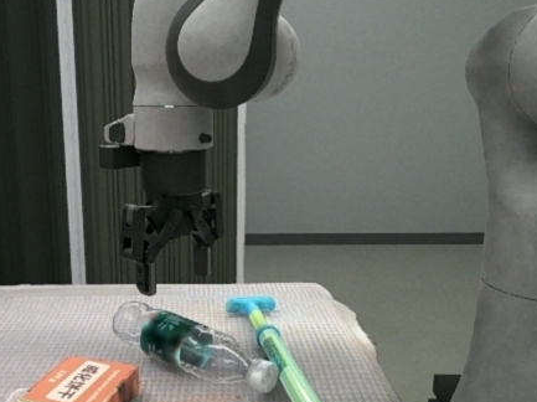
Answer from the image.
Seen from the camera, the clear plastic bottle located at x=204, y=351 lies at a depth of 26 in.
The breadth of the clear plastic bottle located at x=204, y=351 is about 2 in.
